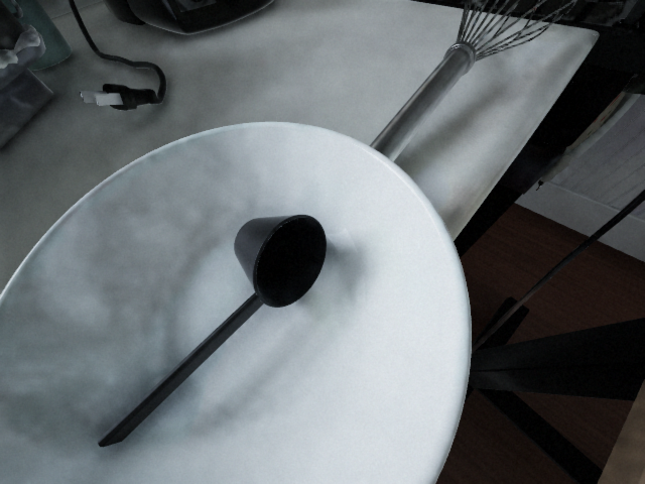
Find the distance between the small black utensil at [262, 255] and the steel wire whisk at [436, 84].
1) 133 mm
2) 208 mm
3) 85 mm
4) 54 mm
1
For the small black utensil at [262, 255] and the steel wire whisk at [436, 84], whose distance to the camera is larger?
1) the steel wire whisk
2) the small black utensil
1
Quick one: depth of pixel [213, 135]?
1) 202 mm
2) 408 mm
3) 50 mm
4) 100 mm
4
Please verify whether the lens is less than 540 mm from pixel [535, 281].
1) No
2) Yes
1
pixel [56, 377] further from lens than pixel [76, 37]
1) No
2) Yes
1
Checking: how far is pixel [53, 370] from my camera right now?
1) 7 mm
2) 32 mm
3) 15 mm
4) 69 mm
4
